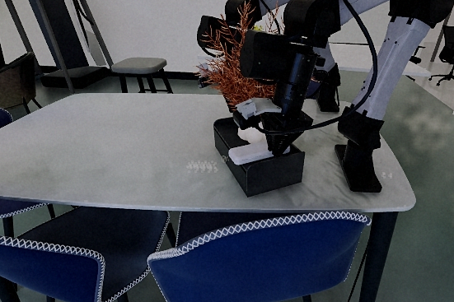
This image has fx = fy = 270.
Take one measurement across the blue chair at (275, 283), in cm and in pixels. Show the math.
Actual size ≈ 41.7 cm
Endpoints: (157, 283), (339, 283)
Size in the image = 339 − 157 = 182 px
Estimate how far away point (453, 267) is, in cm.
128.6
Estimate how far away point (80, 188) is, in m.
0.61
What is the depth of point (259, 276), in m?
0.48
